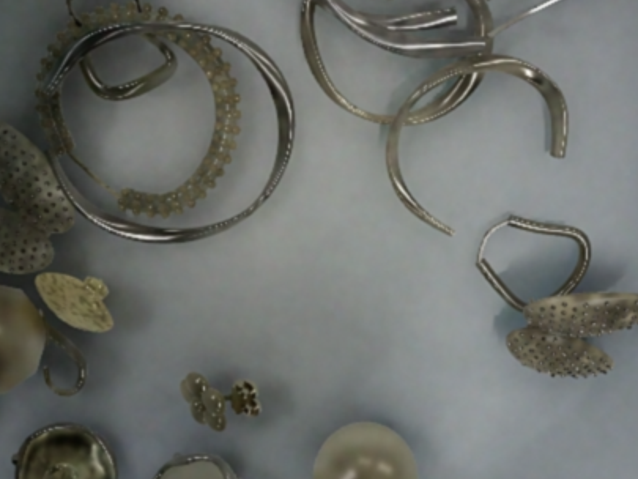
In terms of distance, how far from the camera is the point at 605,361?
0.118 meters

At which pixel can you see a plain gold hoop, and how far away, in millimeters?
[306, 8], 101 millimeters

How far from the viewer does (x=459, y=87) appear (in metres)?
0.105

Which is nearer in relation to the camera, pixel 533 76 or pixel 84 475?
pixel 533 76

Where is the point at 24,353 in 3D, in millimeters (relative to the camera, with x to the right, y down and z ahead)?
(-50, 19, 108)

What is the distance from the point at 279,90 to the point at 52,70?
36 millimetres

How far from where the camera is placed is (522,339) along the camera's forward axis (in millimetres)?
115

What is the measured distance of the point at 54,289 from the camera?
11.3cm

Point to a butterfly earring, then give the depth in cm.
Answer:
[48,204], 10.8 cm

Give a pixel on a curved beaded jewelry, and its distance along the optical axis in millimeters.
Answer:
(46,109), 105 millimeters

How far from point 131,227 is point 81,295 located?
1.5cm

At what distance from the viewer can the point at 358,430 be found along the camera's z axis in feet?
0.391

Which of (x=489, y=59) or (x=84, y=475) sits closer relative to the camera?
(x=489, y=59)

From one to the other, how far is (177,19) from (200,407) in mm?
67

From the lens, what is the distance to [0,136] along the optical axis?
0.108 m

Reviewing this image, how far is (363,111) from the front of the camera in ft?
0.350

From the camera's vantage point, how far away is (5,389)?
109 mm

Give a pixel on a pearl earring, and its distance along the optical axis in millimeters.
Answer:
(358, 476), 113 millimeters

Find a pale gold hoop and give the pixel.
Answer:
(481, 63)

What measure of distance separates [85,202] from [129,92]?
0.020 meters

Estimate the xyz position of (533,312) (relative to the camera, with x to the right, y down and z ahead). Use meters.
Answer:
(0.036, 0.012, 0.109)
